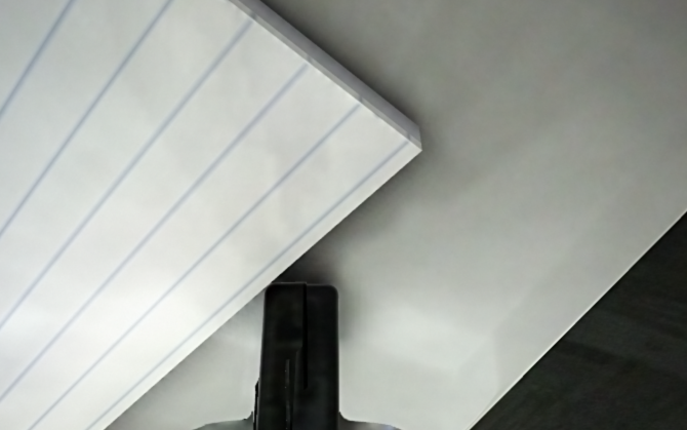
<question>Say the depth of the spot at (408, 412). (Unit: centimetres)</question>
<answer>14.6</answer>
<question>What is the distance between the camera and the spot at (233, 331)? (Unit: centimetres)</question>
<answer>13.1</answer>
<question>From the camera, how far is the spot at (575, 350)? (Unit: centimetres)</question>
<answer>177.5</answer>
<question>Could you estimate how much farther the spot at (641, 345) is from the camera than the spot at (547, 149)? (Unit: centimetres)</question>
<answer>165.6</answer>
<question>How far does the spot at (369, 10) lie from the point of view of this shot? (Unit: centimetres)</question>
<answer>9.0</answer>
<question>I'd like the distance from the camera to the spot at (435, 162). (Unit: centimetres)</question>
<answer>10.6</answer>
